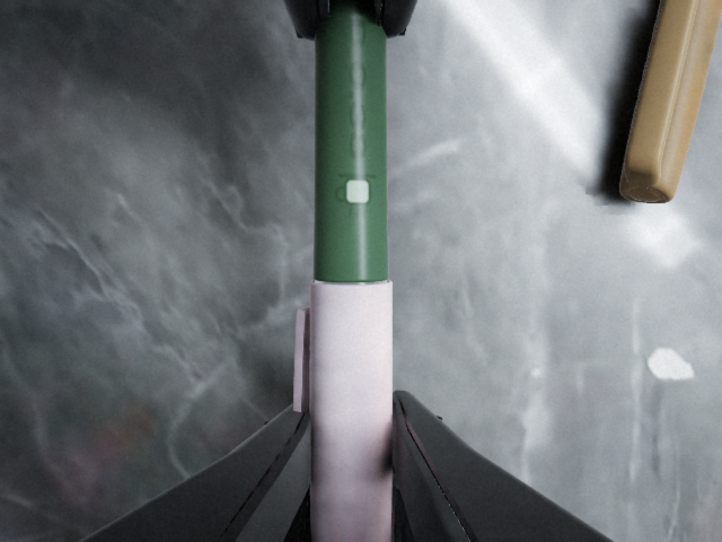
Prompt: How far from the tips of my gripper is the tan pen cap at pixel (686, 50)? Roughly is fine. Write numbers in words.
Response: eleven centimetres

